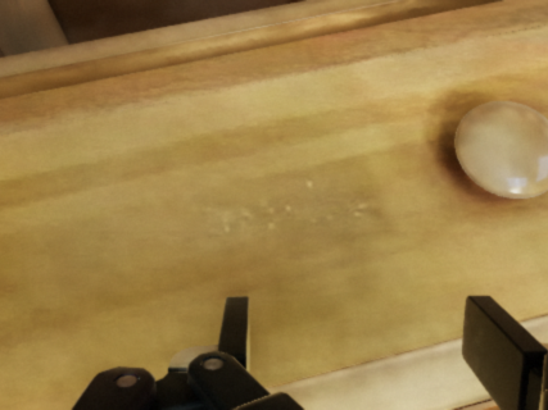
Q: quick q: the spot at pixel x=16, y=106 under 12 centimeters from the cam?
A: No.
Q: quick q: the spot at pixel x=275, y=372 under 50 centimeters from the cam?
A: Yes.
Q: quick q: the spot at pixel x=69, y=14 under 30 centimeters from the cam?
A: No.
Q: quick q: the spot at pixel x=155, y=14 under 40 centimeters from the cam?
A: No.
